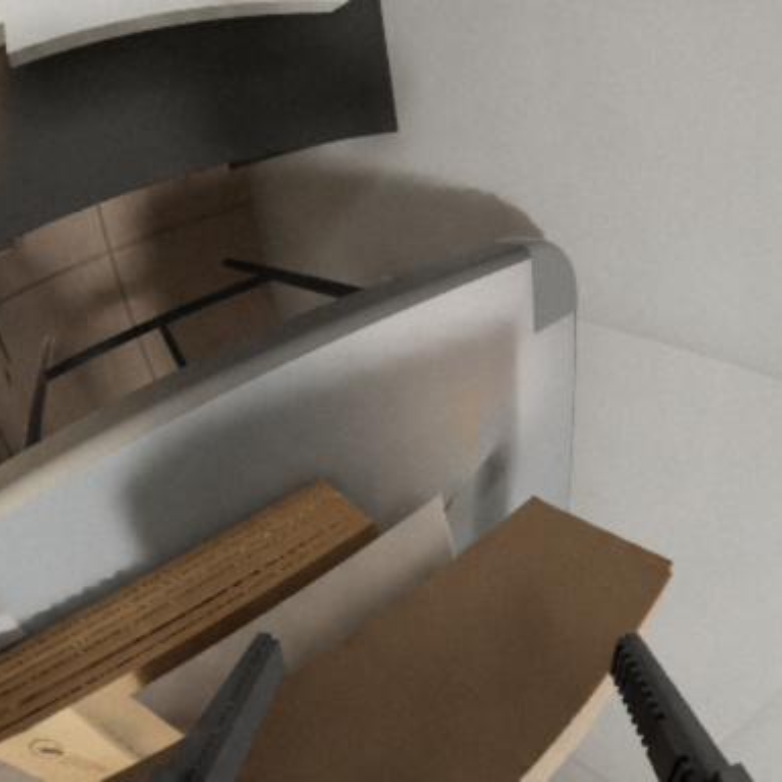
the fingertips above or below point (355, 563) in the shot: below
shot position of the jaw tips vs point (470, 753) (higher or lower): higher
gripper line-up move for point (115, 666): 166 millimeters left; 70 millimeters down
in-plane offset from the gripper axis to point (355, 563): 47 millimeters left; 29 millimeters down
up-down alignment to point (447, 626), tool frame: 27 millimeters down
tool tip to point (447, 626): 63 millimeters
